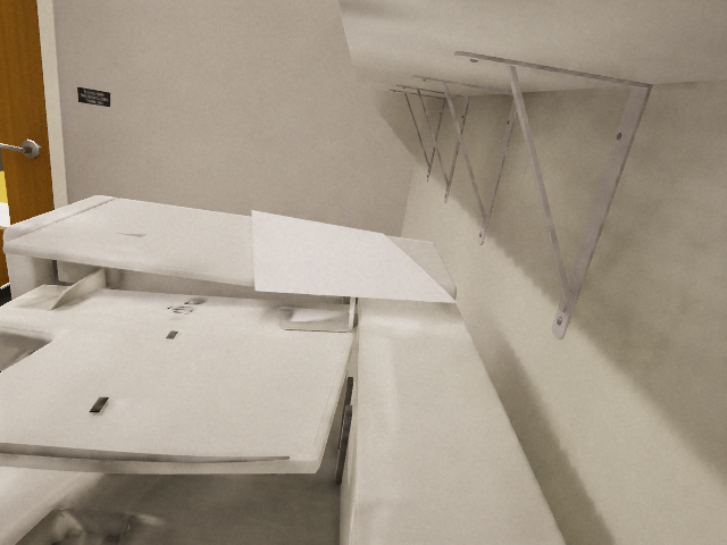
[request] How far does the paper sheet at 369,269 lie from the point of view of this shot?
[reply] 0.497 m
[request] Need depth of the surface at 134,539 from the camera.
[reply] 0.279 m
[request] Out of the surface at 527,492 and the surface at 454,309, which one is the farther away?
[reply] the surface at 454,309
[request] I want to know how far the surface at 448,165 is from the camera.
[reply] 1.362 m
[request] How far from the camera would you say the surface at 210,543 is?
[reply] 0.286 m
[request] What's the as-the-crow-flies distance from the surface at 234,526 to the surface at 210,543?
[reply] 0.021 m
